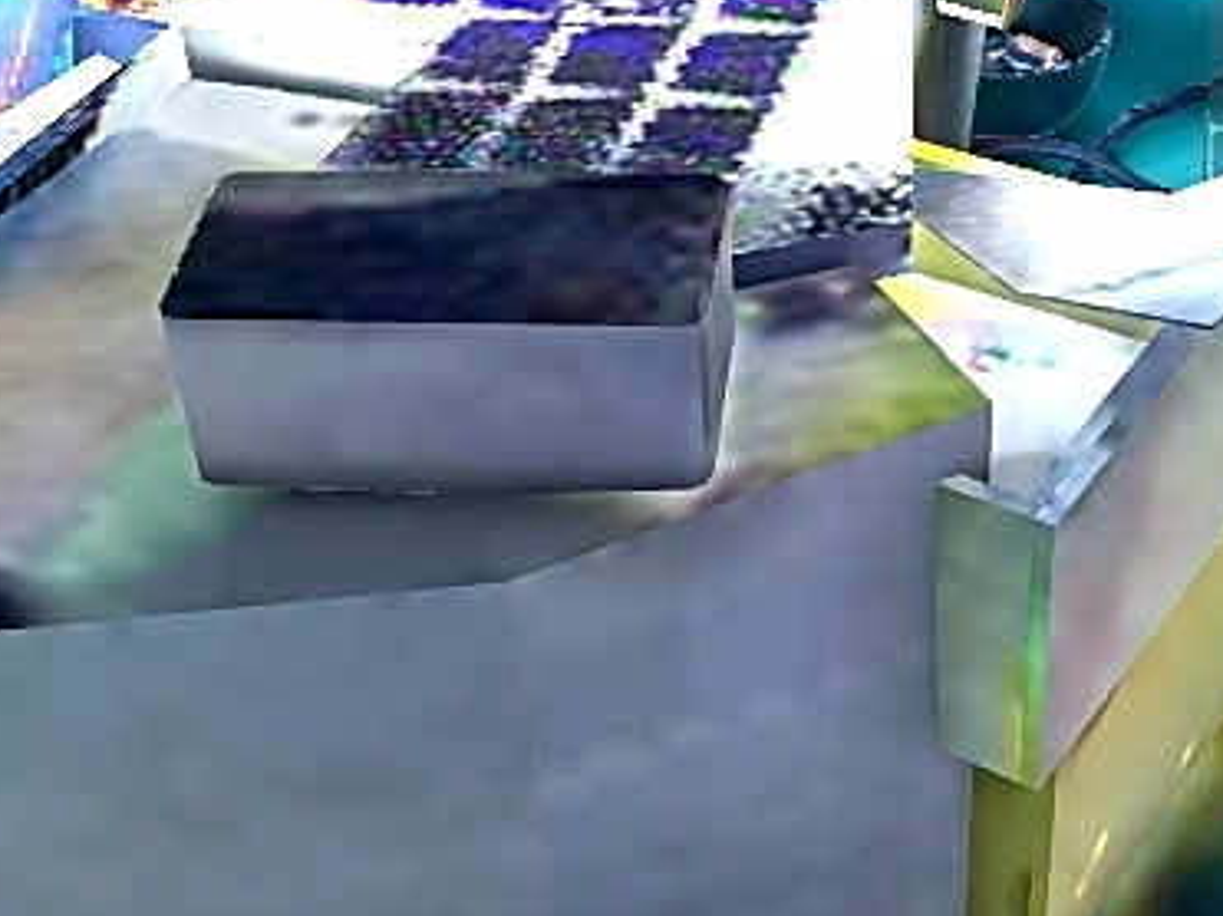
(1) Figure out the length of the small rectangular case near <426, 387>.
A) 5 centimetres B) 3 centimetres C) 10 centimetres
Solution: C
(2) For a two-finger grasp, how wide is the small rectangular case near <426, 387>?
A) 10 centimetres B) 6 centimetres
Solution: B
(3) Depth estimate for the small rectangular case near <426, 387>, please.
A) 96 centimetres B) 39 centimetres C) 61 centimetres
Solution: B
